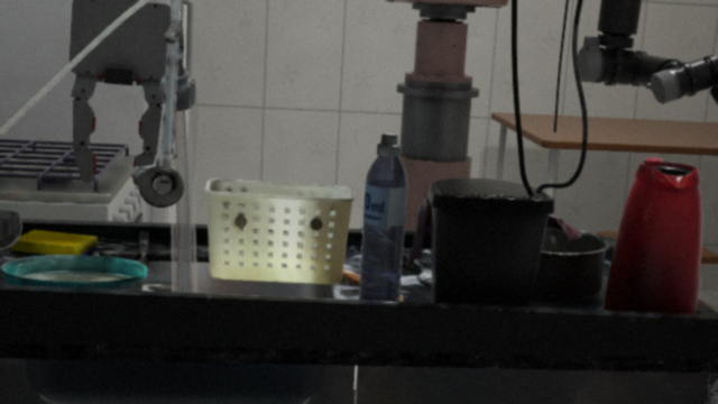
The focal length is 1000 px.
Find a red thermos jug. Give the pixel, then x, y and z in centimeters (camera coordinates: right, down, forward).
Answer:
(657, 220), at (37.0, 2.3, 123.5)

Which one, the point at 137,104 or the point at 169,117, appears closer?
the point at 169,117

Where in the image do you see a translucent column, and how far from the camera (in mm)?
(183, 211), 1346 mm

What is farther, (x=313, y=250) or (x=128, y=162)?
(x=128, y=162)

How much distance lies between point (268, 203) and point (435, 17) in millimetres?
906

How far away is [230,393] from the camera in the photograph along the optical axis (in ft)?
4.302

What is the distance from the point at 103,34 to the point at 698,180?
74.4 cm

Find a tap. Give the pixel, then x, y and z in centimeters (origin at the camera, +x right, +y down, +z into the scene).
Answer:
[166,177], at (-21.5, -2.7, 111.2)

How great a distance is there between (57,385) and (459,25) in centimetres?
104.0

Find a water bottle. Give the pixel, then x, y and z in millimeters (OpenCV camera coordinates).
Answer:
[375,236], at (20, 43, 1242)

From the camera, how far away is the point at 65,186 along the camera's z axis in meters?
2.007

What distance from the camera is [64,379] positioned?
128.7cm

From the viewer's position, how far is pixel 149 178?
1.112 meters

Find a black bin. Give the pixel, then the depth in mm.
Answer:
[495,268], 1221 mm

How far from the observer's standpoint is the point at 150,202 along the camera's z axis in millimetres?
1117

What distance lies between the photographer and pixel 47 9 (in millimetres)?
2582

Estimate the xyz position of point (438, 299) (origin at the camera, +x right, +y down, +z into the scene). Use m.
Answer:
(0.097, 0.120, 1.228)

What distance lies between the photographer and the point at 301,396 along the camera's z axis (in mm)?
1331

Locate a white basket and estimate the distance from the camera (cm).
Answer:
(319, 266), 115.4 cm

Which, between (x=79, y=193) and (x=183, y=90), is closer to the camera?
(x=183, y=90)

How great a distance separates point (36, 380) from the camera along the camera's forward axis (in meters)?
1.297

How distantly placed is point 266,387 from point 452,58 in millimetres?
866

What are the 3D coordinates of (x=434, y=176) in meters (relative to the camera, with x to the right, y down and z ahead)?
(0.148, -0.049, 1.948)
